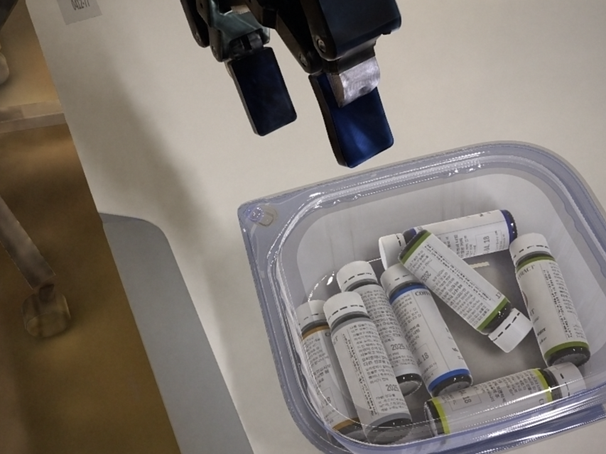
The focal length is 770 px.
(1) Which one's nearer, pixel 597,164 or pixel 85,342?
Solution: Pixel 597,164.
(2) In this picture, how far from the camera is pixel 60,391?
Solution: 1.22 m.
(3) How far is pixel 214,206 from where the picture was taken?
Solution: 0.50 m.
